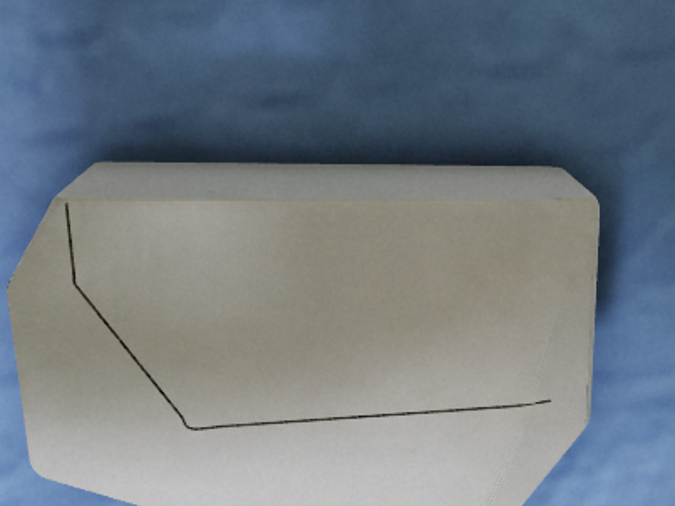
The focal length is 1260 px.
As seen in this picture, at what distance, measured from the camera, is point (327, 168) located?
0.149 meters

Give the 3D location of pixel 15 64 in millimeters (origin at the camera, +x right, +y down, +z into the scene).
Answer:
(-38, -22, 152)

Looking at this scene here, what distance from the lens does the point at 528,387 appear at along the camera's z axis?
0.135 metres

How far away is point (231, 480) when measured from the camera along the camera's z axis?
0.454ft

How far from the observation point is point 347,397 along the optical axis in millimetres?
135

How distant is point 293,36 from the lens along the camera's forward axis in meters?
0.149

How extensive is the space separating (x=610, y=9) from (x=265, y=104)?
43 mm

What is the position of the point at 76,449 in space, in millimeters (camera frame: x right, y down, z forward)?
(-28, 21, 138)

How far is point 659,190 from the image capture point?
0.151 meters

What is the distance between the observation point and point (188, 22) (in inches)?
5.90

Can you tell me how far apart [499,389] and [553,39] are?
0.043 metres

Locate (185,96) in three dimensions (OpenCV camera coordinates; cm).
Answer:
(-1.8, -1.9, 15.2)

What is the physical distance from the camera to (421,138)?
0.496 ft

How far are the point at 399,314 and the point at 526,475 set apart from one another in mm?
24

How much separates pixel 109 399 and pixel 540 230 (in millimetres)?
49

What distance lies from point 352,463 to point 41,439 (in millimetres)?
33

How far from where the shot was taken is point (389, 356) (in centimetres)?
13.4

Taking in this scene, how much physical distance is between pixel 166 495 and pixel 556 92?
2.53 inches
